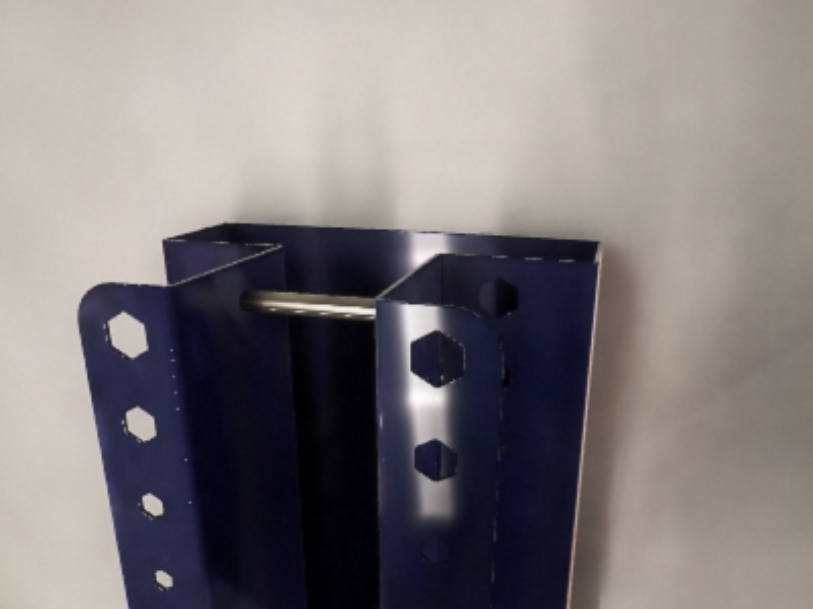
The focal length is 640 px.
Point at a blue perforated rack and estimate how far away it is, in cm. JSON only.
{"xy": [346, 382], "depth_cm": 21.9}
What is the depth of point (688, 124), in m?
0.17
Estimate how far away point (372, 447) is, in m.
0.22
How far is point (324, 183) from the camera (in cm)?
20.1
